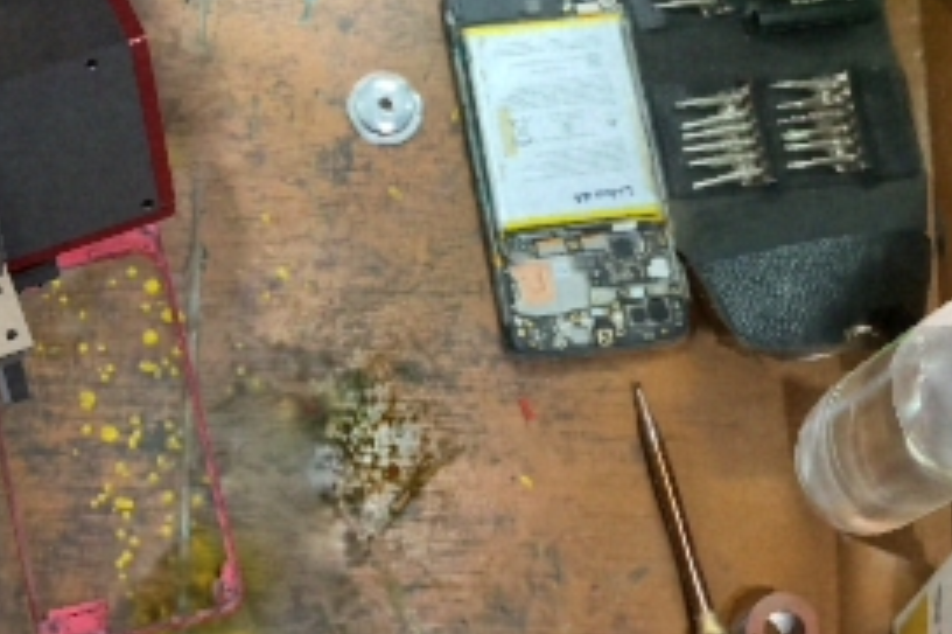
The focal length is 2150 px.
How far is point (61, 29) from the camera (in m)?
0.67
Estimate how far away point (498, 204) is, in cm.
83.1
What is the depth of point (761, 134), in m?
0.85
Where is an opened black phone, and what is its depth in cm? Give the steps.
Position in the image: (519, 127)
Endpoints: (473, 181), (653, 147)
Size in pixels = sqrt((653 - 473)^2 + (181 - 147)^2) = 183 px
True size ≈ 7.3 cm
Depth = focal length * true size / size in pixels = 2150 * 7.3 / 183 = 85.8 cm
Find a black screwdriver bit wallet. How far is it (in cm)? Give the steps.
Position in the image: (796, 19)
Endpoints: (654, 150), (902, 91)
Size in pixels = sqrt((902 - 654)^2 + (150 - 91)^2) = 255 px
True size ≈ 10.7 cm
Depth = focal length * true size / size in pixels = 2150 * 10.7 / 255 = 90.2 cm
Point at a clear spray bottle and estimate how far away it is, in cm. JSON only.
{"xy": [869, 432], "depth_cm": 73.4}
